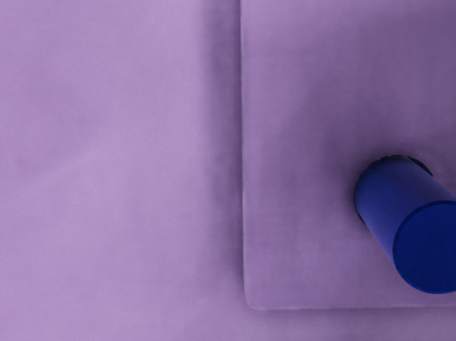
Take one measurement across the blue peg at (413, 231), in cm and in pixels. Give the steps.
Physical size ≈ 1.6 cm
Edges: (390, 261), (448, 189)
Size in the image = √((448 − 390)² + (261 − 189)²) = 92 px
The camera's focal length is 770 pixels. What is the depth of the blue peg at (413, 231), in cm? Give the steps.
Depth = focal length × physical size / size in the image = 770 × 1.6 / 92 = 13.4 cm
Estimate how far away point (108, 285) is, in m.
0.18
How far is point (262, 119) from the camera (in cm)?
15.5
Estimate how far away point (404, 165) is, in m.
0.15
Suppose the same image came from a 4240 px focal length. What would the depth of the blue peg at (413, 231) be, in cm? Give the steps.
Depth = focal length × physical size / size in the image = 4240 × 1.6 / 92 = 73.7 cm
